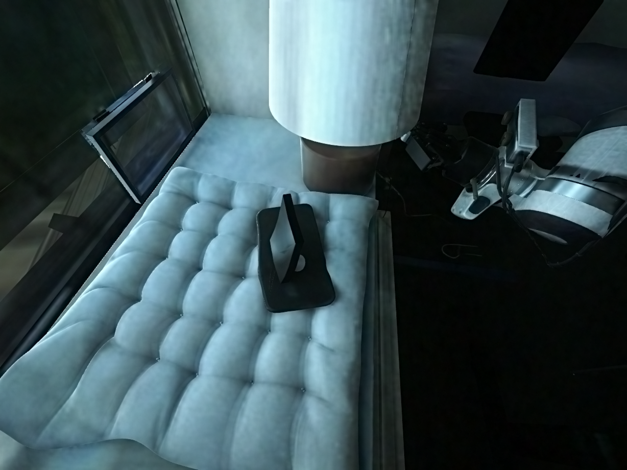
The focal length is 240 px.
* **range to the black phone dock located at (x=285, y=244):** 32.3 centimeters
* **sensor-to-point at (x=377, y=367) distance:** 52.7 centimeters
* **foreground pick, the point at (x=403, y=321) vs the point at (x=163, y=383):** the point at (x=163, y=383)
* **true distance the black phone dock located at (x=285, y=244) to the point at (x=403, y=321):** 105.9 centimeters
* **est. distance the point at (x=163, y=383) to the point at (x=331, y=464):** 20.4 centimeters
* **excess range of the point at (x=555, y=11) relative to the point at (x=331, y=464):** 95.3 centimeters
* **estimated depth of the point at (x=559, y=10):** 119.0 centimeters
